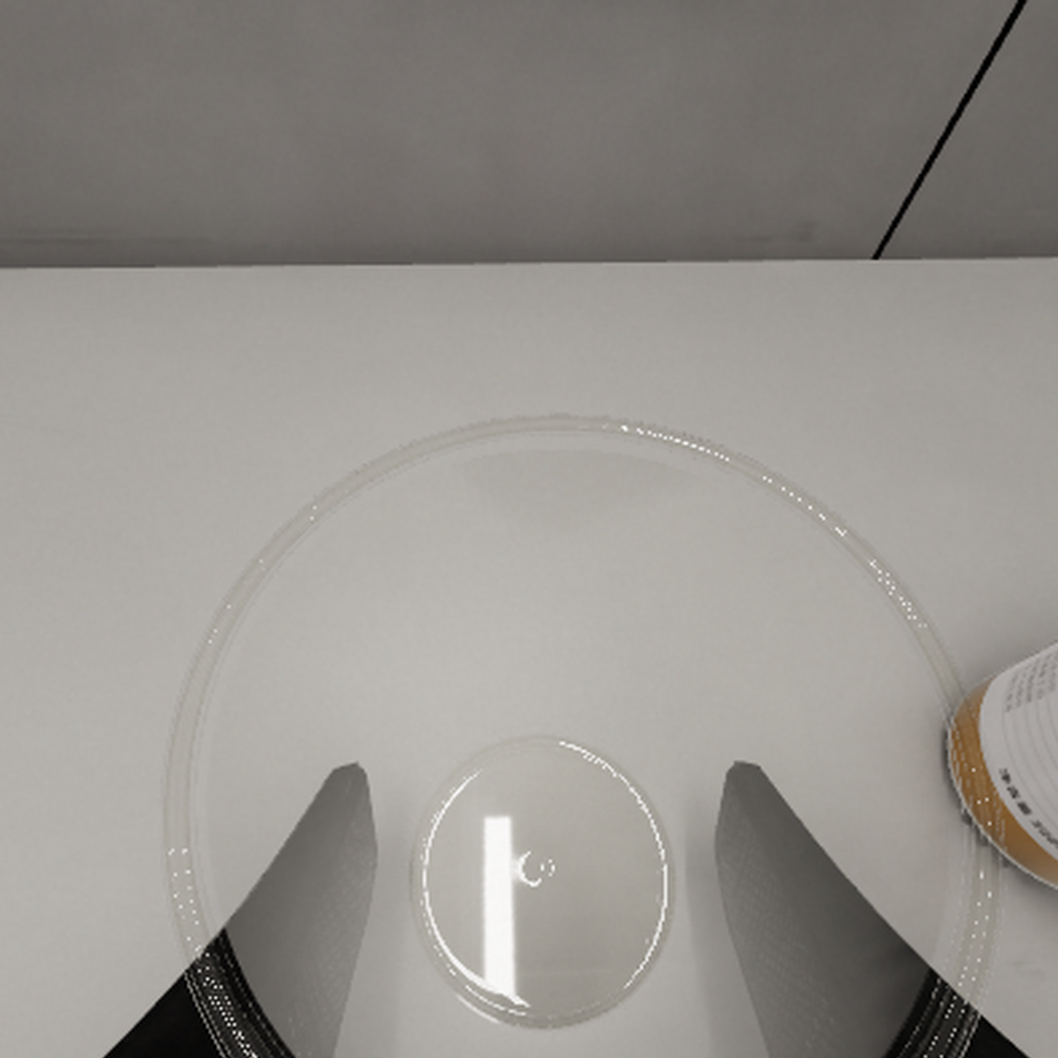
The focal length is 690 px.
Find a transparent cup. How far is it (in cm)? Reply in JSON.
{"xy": [585, 697], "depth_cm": 13.5}
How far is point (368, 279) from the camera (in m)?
0.249
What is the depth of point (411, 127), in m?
0.215
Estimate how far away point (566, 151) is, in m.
0.223
